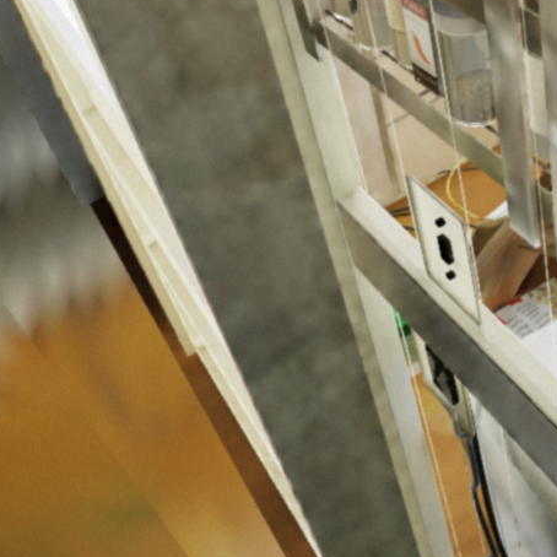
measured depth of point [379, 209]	87.6 centimeters
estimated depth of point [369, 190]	248.2 centimeters
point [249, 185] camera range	91.0 centimeters
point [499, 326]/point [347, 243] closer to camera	Point [499, 326]
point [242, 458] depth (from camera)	214.4 centimeters
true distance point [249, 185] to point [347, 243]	12.3 centimeters
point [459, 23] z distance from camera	54.0 centimeters
